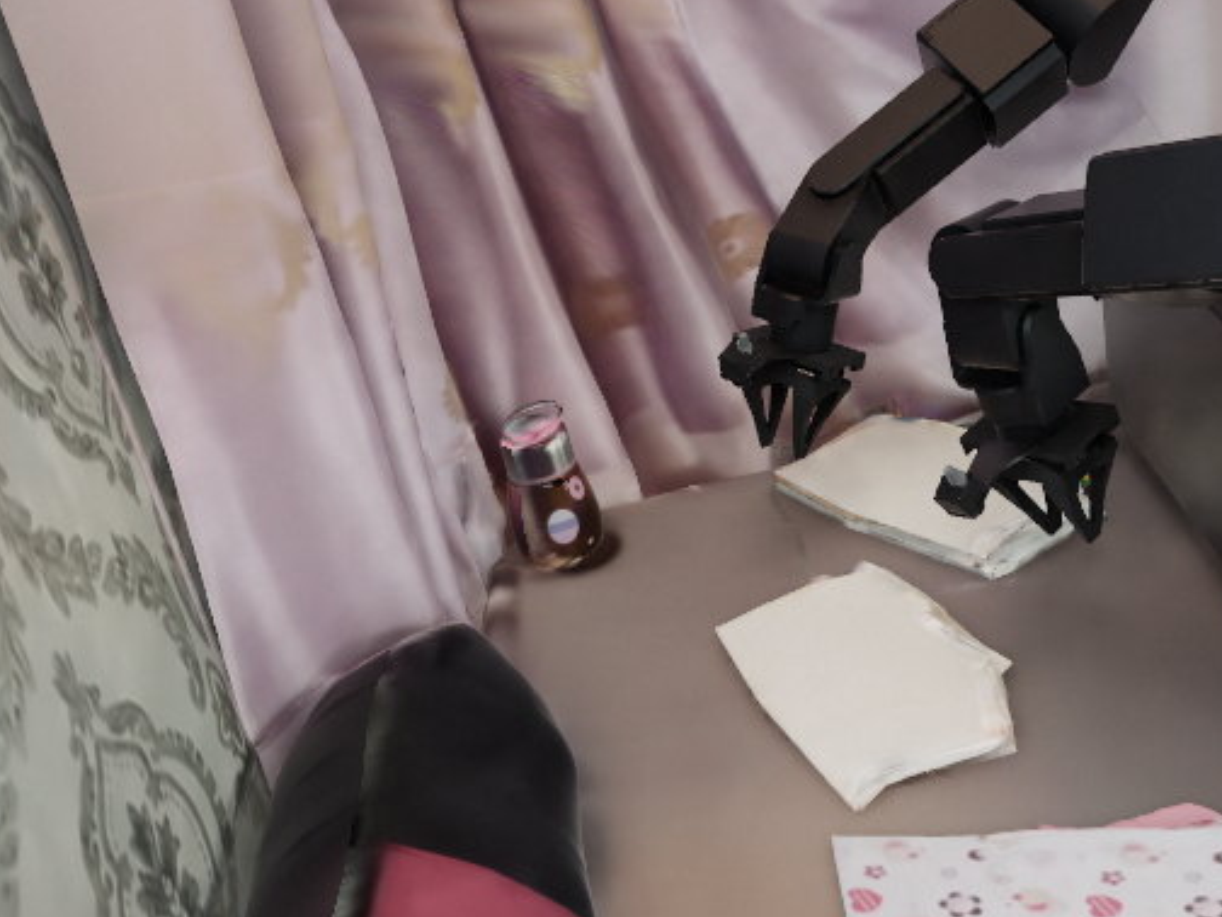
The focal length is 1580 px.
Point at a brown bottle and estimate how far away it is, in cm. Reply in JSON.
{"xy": [546, 525], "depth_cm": 142.0}
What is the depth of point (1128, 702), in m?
1.124
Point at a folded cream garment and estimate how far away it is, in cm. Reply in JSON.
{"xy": [876, 641], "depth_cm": 122.2}
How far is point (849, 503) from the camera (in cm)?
140.5
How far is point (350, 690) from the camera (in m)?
1.054
